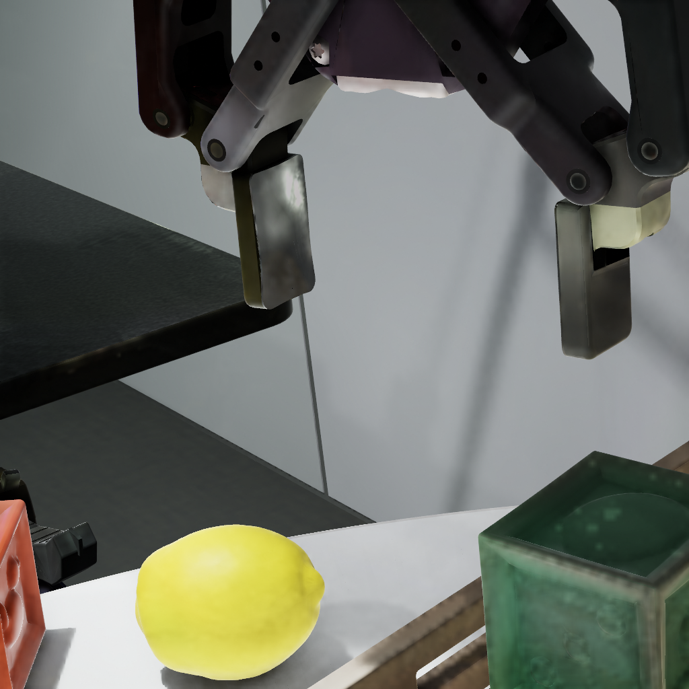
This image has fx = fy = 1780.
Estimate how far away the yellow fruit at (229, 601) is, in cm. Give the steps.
True size ≈ 6.0 cm
Edge pixels: (148, 642), (311, 561)
Size in the image = √((311 - 148)² + (642 - 561)²) = 182 px
Distance from the camera = focal length × true size / size in the image = 1780 × 6.0 / 182 = 58.7 cm
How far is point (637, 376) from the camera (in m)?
1.732
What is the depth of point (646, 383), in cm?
172.5
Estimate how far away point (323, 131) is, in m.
2.066
